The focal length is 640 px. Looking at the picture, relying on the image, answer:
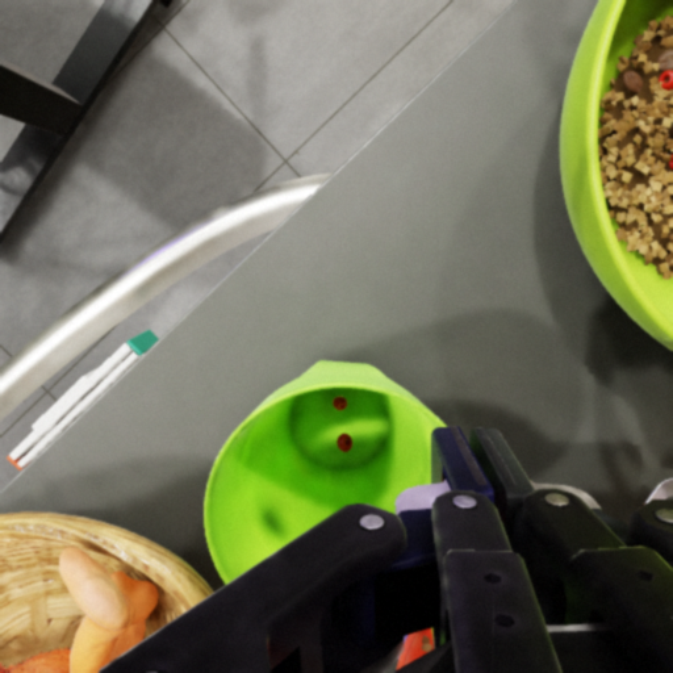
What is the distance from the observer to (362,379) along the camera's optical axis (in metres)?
0.203

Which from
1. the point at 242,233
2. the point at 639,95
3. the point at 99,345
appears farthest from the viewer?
the point at 99,345

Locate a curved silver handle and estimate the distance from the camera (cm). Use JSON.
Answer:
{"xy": [225, 220], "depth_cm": 37.0}

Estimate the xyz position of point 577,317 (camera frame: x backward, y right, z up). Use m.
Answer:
(-0.302, 0.113, 0.009)

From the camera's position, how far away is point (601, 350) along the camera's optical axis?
305 mm

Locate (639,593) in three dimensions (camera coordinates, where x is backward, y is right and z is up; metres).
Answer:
(-0.086, 0.040, -0.034)

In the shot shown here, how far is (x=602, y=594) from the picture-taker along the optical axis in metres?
0.089

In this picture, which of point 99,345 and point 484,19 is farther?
point 99,345

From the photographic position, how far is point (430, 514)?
12.7cm

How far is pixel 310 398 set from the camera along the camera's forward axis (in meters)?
0.304

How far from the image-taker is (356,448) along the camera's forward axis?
1.009 feet

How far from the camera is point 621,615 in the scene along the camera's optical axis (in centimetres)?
8.5

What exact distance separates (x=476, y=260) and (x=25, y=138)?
0.980 meters

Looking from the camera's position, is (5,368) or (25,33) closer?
(5,368)

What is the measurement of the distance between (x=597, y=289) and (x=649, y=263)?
2.7 cm

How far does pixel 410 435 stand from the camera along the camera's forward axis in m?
0.275

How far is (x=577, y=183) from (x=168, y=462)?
0.220 m
